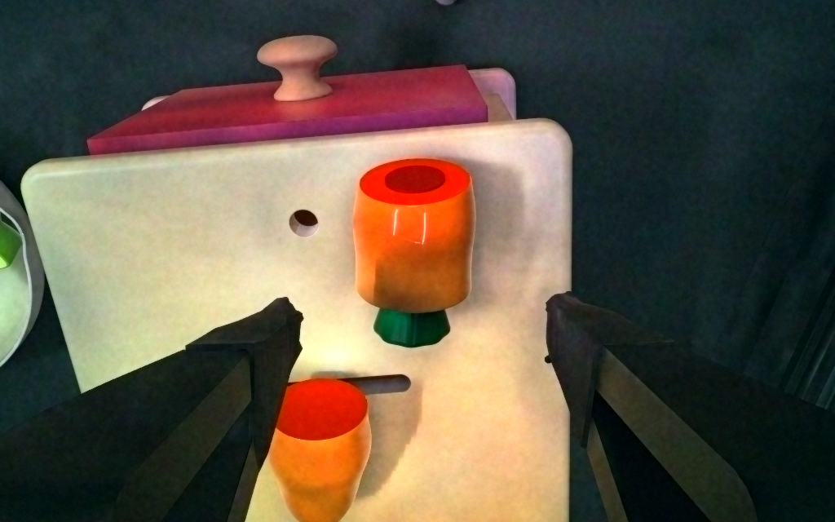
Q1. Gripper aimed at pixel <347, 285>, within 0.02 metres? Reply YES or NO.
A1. NO.

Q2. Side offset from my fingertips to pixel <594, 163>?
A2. About 0.074 metres right, I think.

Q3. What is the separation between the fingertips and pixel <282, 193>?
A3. Around 0.065 metres to pixel <282, 193>.

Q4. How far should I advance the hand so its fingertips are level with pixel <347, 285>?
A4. 0.048 metres.

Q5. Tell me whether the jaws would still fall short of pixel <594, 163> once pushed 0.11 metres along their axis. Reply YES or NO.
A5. YES.

